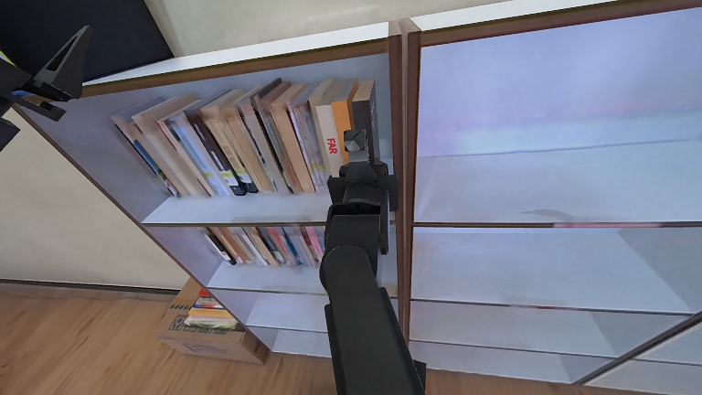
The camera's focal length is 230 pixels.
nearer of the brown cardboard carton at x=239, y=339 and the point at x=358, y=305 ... point at x=358, y=305
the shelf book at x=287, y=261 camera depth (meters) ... 0.737
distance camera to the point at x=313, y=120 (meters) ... 0.432
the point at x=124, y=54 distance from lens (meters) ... 0.421
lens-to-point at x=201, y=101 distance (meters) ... 0.476
